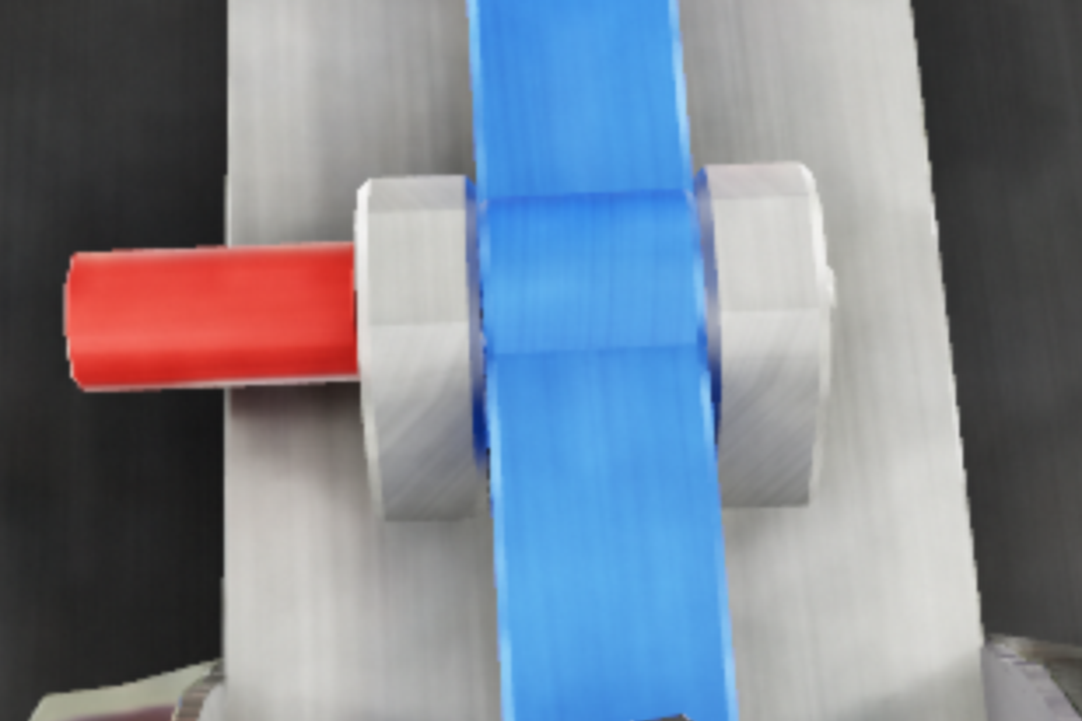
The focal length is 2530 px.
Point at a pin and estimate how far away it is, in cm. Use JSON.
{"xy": [250, 320], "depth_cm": 20.8}
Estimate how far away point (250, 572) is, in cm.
21.5
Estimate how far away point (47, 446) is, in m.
0.251
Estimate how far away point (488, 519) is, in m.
0.217
